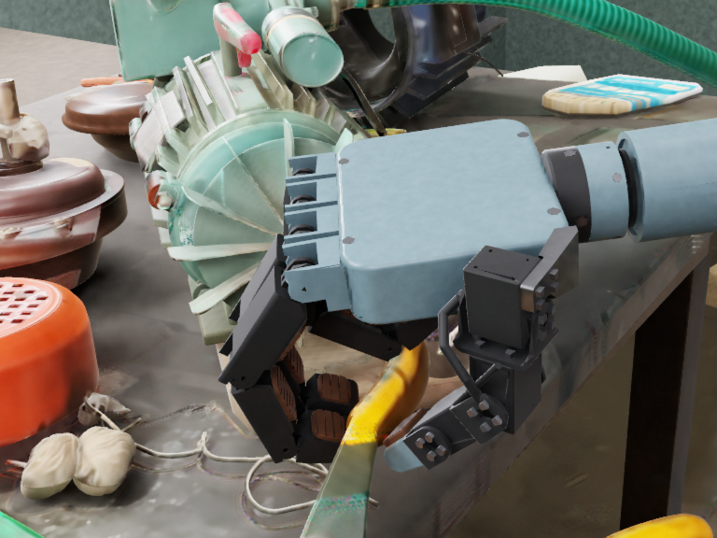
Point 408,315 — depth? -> Point 408,315 sits about 38.1 cm away.
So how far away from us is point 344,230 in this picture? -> Roughly 39.1 cm.
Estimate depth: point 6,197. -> It's about 63.7 cm away.
